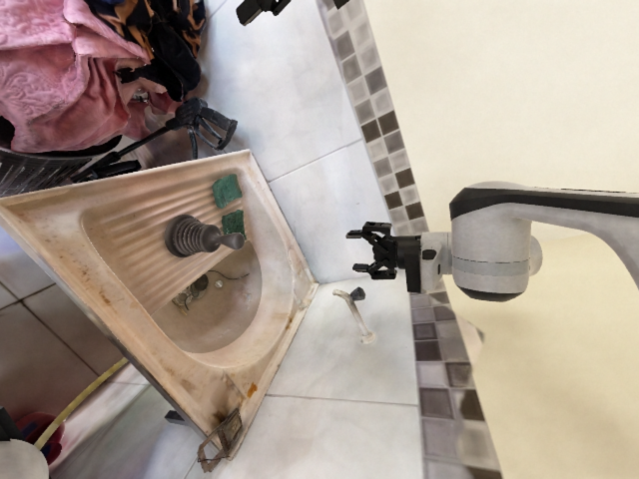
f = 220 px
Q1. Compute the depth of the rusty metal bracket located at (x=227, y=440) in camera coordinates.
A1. The z-distance from the camera to the rusty metal bracket located at (x=227, y=440) is 44.9 centimetres.

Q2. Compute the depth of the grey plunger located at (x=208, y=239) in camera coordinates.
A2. The z-distance from the camera to the grey plunger located at (x=208, y=239) is 51.4 centimetres.

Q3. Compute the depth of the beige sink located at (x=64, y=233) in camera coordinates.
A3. The z-distance from the camera to the beige sink located at (x=64, y=233) is 33.6 centimetres.

